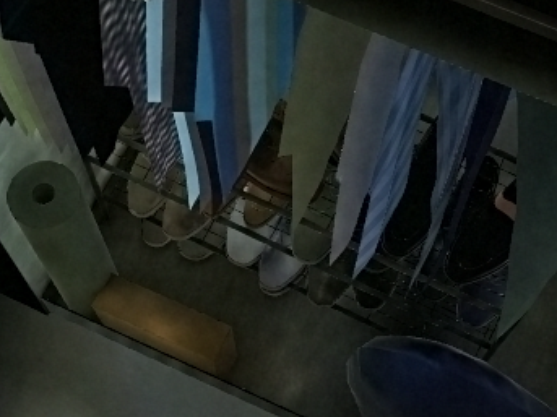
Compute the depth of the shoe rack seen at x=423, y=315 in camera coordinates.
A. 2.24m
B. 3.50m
A
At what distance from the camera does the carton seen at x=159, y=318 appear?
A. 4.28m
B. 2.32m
B
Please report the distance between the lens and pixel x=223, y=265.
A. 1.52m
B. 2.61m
B
